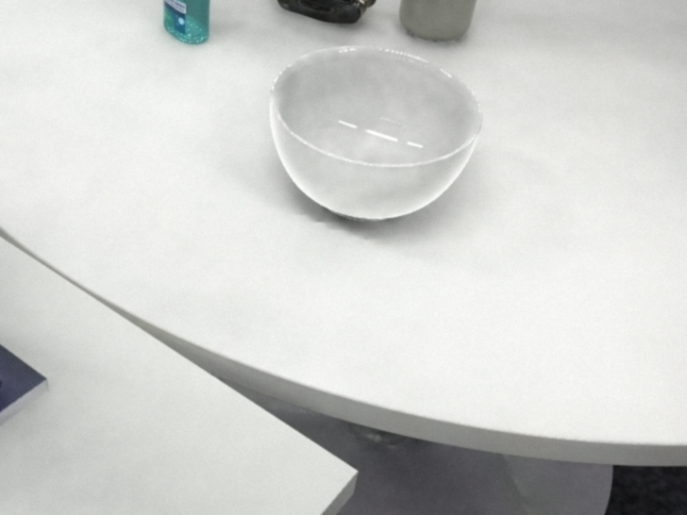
Input: is the white bowl located at (398, 157) further away than 590mm from cam
Output: Yes.
Input: How far is the surface at (452, 78) from where the picture was taken? Use a full sentence.
Output: In camera coordinates, the surface at (452, 78) has a depth of 757mm.
Input: Does the turquoise bottle located at (190, 13) sit beyond the 2100mm mark from the camera?
Output: No.
Input: how far is it the turquoise bottle located at (190, 13) to the white bowl located at (398, 157)
Use a full sentence.
Output: A string stretched from the turquoise bottle located at (190, 13) to the white bowl located at (398, 157) would measure 243mm.
Input: Which one is less deep in the scene, the surface at (597, 159) or the surface at (559, 466)? Use a full sentence.
Output: Between the surface at (559, 466) and the surface at (597, 159), the nearer to the camera turns out to be the surface at (597, 159).
Input: Estimate the camera's range to the surface at (278, 21). Use a full sentence.
Output: From the viewpoint of this photo, the surface at (278, 21) is 946mm away.
